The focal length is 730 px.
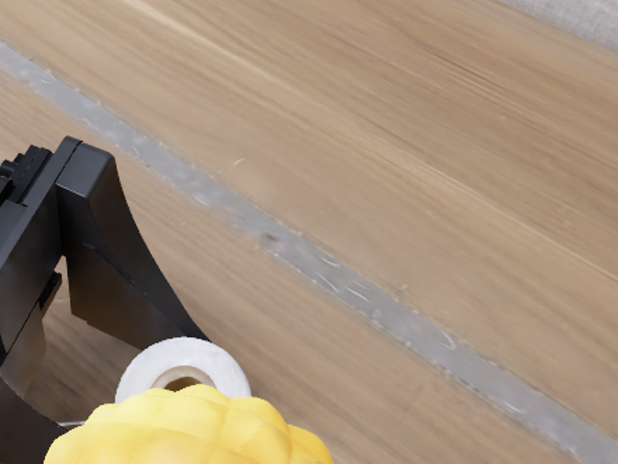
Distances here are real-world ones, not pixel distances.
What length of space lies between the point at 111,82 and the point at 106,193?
0.257 metres

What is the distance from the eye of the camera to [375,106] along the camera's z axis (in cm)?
47.8

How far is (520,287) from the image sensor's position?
415mm

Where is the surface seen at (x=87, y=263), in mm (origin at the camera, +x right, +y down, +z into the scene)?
(-80, 11, 257)

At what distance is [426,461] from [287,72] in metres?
0.257

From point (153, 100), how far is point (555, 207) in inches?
9.89

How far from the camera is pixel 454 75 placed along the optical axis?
1.640 feet

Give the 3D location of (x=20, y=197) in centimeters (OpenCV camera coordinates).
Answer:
(-9.2, -1.1, 22.3)

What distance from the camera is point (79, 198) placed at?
22.3 cm

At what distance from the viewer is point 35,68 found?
1.535 feet

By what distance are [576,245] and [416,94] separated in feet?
0.440

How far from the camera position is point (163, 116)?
45.6cm

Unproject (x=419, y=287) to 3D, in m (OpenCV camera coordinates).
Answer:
(0.057, 0.028, 0.408)

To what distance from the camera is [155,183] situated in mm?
427

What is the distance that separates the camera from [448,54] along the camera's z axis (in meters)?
0.511

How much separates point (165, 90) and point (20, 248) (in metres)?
0.274

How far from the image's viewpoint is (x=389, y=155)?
45.6 centimetres
